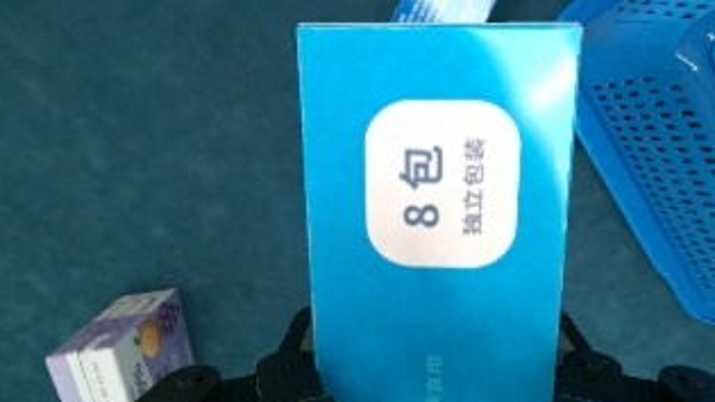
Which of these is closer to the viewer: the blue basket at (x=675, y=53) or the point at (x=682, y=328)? Between the blue basket at (x=675, y=53) and the point at (x=682, y=328), the lens is nearest to the blue basket at (x=675, y=53).
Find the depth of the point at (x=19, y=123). The point at (x=19, y=123) appears at a camera distance of 14.5 inches.
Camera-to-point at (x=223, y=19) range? The z-distance from the camera to the point at (x=223, y=19) is 13.3 inches.
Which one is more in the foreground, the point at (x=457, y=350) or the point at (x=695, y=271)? Of the point at (x=695, y=271) and the point at (x=457, y=350), the one nearer the lens is the point at (x=457, y=350).
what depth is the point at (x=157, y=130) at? The z-distance from the camera to the point at (x=157, y=130) is 14.2 inches.
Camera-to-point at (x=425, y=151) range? From the viewpoint of this photo, the point at (x=425, y=151) is 3.9 inches away.
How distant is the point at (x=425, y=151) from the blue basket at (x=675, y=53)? Taking depth into account, the blue basket at (x=675, y=53) and the point at (x=425, y=151) are 7.9 inches apart.
